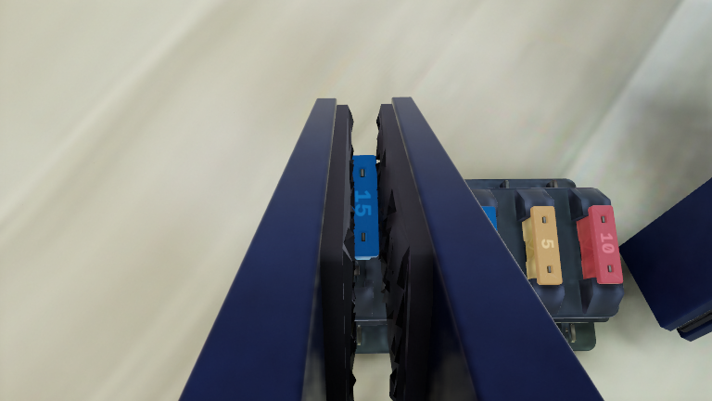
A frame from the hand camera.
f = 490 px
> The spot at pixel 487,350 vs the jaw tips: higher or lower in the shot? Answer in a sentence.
In the shot, the spot at pixel 487,350 appears lower than the jaw tips.
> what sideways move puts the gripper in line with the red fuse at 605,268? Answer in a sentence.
The horizontal offset in the image from the tool tip to the red fuse at 605,268 is 6cm to the right.
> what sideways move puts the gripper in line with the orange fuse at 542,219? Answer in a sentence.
The horizontal offset in the image from the tool tip to the orange fuse at 542,219 is 4cm to the right.
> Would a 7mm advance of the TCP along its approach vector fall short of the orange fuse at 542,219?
Yes
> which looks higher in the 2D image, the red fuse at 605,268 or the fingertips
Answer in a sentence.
In the 2D image, the fingertips appear higher than the red fuse at 605,268.
